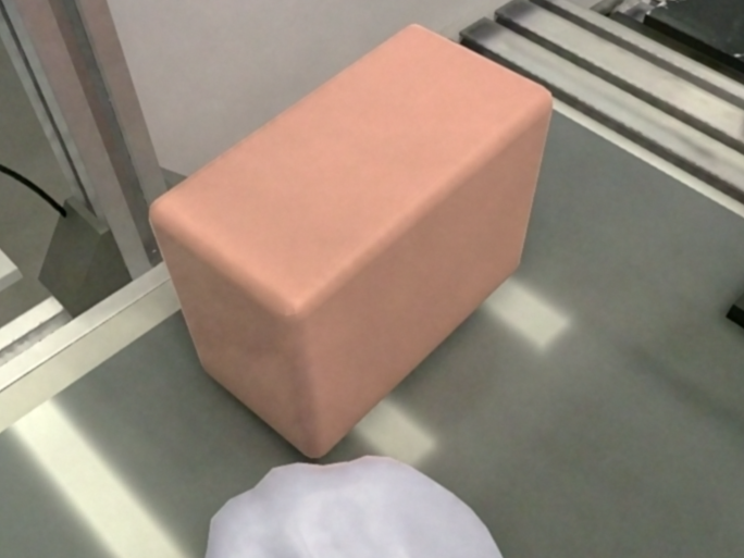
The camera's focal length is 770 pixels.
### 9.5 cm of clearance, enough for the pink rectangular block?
no

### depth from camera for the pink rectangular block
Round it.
24 cm

